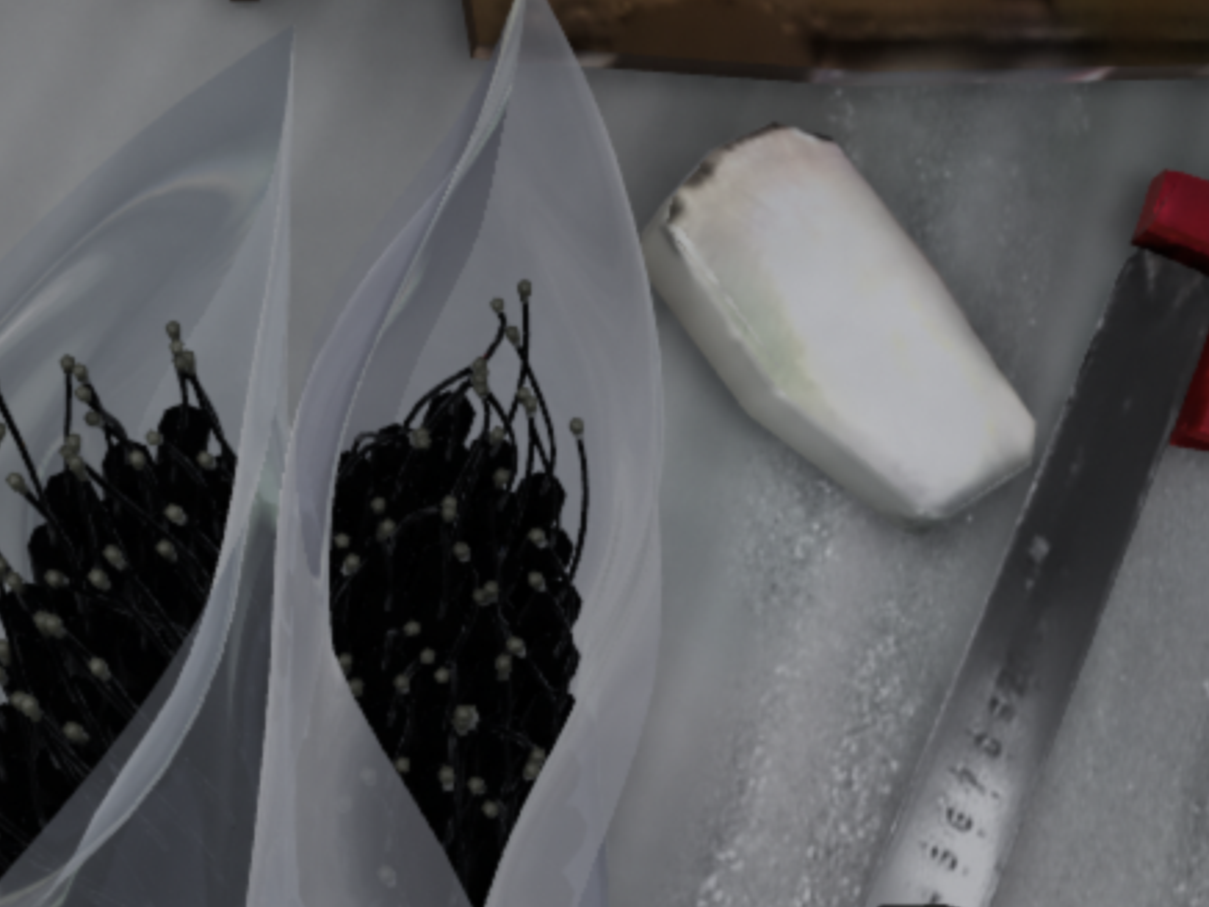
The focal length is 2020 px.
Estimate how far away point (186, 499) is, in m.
0.354
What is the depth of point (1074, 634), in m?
0.497
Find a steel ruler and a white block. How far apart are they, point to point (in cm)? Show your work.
Steel ruler: pixel (953, 792), depth ≈ 47.5 cm
White block: pixel (751, 297), depth ≈ 48.5 cm
Difference across the image ≈ 12.6 cm
Depth difference = 48.5 - 47.5 = 1.0 cm
Distance = √(difference across the image² + depth difference²) = √(12.6² + 1.0²) = 12.6 cm
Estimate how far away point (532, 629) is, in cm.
36.7
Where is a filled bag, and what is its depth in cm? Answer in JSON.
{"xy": [496, 698], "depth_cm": 35.3}
